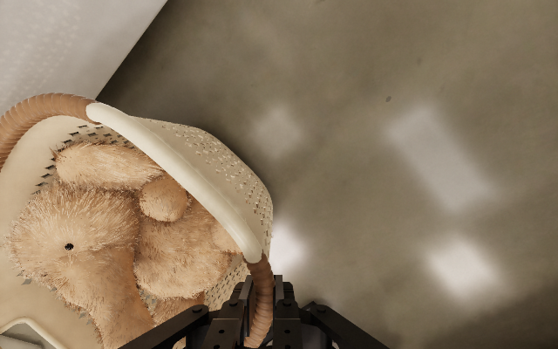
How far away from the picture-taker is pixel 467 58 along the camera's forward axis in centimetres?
22.4

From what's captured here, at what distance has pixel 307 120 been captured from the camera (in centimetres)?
26.6

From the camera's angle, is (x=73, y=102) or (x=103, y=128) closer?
(x=73, y=102)

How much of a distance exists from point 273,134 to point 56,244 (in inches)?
8.66

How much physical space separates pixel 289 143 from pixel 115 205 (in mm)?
184

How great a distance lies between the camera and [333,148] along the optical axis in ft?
0.883

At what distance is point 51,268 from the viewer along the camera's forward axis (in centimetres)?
18.4

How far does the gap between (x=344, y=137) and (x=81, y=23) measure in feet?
0.840

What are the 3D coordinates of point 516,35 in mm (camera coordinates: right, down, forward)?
(217, -127, 213)

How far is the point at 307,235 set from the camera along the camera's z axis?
0.305m

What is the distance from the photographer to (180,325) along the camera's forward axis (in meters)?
0.112

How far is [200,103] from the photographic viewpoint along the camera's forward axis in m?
0.282

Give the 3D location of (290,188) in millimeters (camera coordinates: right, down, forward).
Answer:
(15, 18, 292)

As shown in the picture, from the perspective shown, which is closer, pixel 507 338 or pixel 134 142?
pixel 134 142

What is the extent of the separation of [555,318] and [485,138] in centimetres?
24.3

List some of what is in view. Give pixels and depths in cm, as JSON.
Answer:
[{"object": "plush toy", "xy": [54, 234], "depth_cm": 18.3}]

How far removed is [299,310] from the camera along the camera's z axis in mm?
132

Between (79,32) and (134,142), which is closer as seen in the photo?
(134,142)
